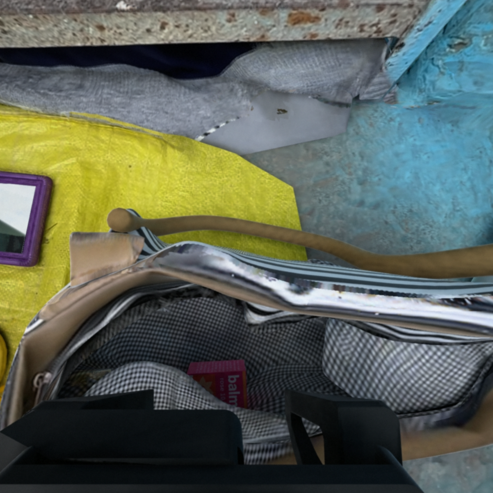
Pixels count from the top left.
I need to move sideways to line up with the spot at (469, 464), and the move is 29.4 centimeters to the right.
Ignoring sideways offset, the spot at (469, 464) is ahead of the fingertips along the gripper's axis by 18.4 centimeters.
Relative to where the jaws point in the wrist view, the purple framed mirror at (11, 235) is 11.4 centimeters up.
The forward distance from the fingertips along the gripper's pointing direction to the purple framed mirror is 16.8 centimeters.
